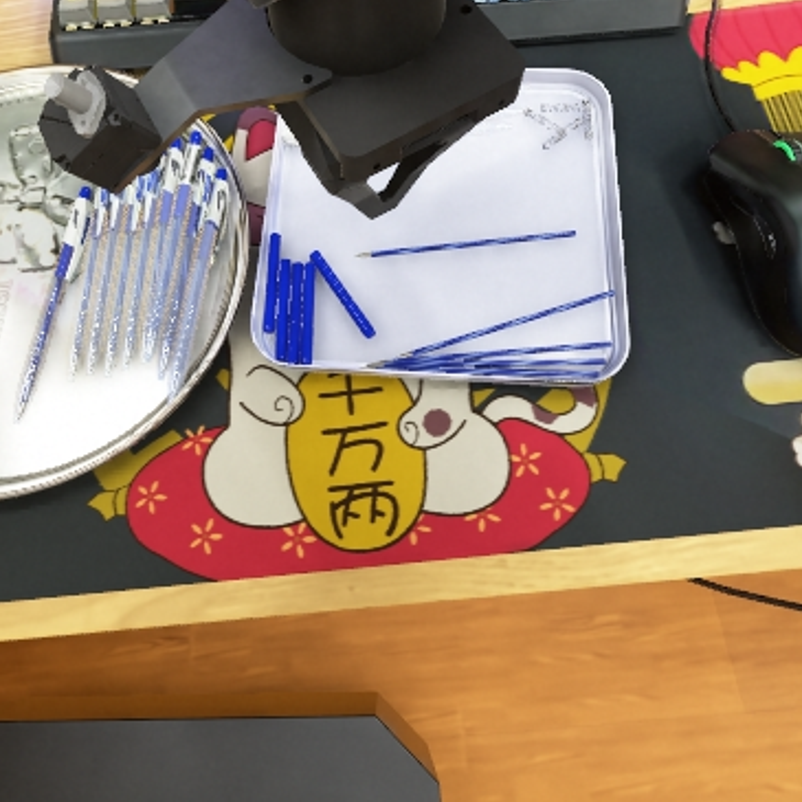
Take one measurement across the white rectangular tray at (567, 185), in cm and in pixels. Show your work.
Real size ≈ 18.9 cm
Edges: (264, 227), (621, 227)
Size in pixels = 621 - 264 = 357 px
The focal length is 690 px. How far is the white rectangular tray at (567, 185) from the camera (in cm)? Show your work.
Distance from the camera = focal length · real size / size in pixels = 690 · 18.9 / 357 = 36.5 cm
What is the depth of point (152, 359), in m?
0.357
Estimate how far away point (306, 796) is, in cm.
70.5
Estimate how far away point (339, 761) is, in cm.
71.5
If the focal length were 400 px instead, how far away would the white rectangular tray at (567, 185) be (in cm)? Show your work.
Distance from the camera = focal length · real size / size in pixels = 400 · 18.9 / 357 = 21.2 cm
